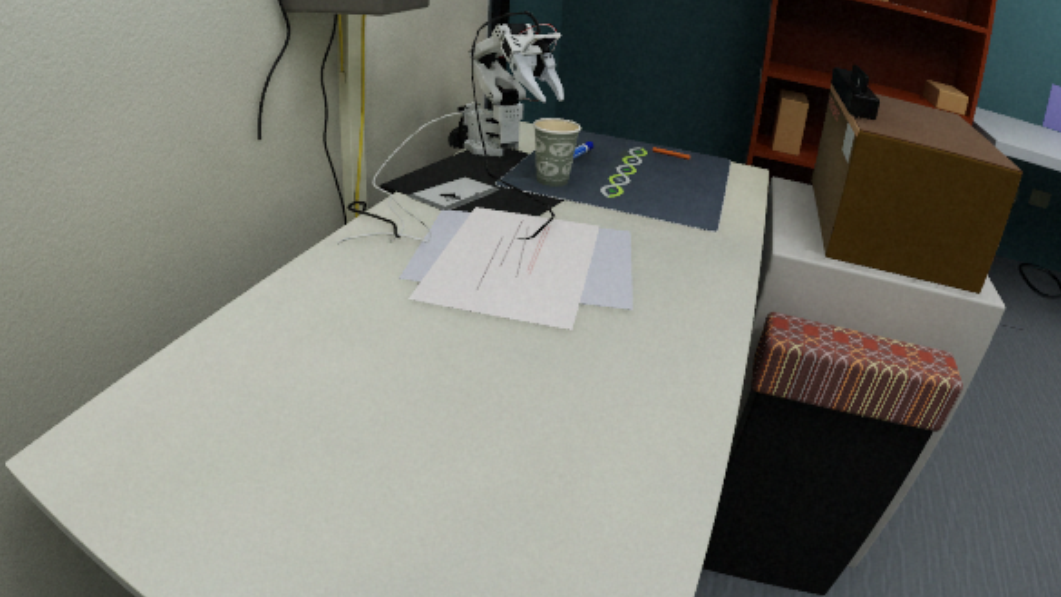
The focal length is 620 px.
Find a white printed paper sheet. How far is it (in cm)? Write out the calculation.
Pixel: (530, 274)
Edge pixels: (442, 251), (585, 278)
Apparent size = sqrt((585 - 442)^2 + (278 - 251)^2) = 146 px
Actual size: about 19.4 cm
Distance from the camera = focal length * actual size / apparent size = 620 * 19.4 / 146 = 82.4 cm
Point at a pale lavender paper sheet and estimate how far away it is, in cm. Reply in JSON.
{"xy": [608, 245], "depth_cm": 86.6}
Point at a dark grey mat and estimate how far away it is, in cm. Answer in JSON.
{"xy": [642, 173], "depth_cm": 113.6}
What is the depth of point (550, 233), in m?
0.895
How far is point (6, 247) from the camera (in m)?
0.488
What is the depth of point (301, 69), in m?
0.861
